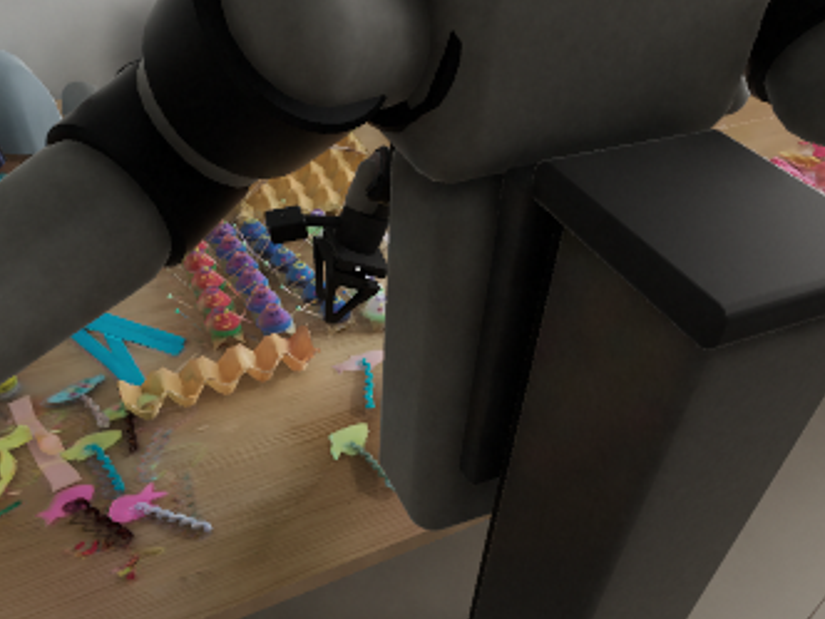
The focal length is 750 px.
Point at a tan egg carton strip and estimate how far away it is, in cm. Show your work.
Pixel: (227, 371)
Edge pixels: (124, 403), (312, 344)
Size in pixels = √((312 - 124)² + (403 - 344)²) = 197 px
True size ≈ 24.2 cm
Depth = focal length · true size / size in pixels = 750 · 24.2 / 197 = 92.1 cm
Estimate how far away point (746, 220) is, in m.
0.31
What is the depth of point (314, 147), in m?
0.33
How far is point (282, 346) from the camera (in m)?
0.96
